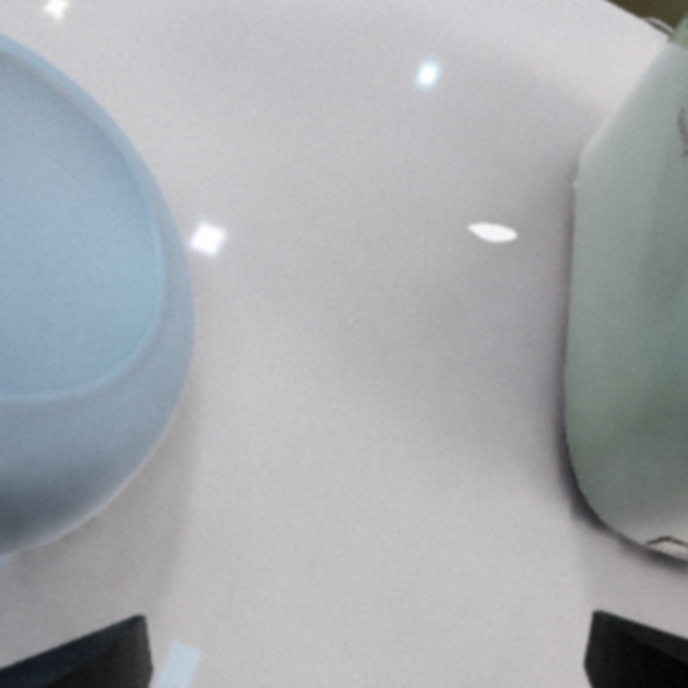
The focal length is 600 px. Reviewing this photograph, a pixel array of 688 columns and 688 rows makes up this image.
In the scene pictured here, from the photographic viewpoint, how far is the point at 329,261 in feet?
0.938

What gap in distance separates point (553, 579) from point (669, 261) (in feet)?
0.472

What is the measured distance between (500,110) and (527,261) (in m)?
0.125

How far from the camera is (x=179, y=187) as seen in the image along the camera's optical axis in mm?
290

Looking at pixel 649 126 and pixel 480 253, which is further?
pixel 480 253

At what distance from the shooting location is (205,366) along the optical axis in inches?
9.81

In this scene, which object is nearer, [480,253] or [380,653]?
[380,653]

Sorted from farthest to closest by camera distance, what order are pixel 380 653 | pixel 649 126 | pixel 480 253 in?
pixel 480 253, pixel 649 126, pixel 380 653

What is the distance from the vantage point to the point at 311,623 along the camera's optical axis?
8.28 inches

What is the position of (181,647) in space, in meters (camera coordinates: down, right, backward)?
(0.111, -0.061, -0.196)

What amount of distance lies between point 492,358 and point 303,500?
0.375ft

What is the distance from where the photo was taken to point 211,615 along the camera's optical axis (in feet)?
0.670

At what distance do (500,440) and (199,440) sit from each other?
0.132 meters

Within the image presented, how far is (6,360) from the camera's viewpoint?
0.453ft

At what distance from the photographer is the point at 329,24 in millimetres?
379

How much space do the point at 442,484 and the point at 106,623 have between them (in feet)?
0.489

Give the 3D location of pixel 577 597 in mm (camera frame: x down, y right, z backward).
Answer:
(110, 106, -236)

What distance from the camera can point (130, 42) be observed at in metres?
0.338

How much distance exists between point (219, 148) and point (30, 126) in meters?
0.133

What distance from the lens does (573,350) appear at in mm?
270

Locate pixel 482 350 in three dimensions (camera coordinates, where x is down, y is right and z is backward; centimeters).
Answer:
(0.2, 6.6, -28.1)

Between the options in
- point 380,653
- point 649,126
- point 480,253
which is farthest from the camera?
point 480,253
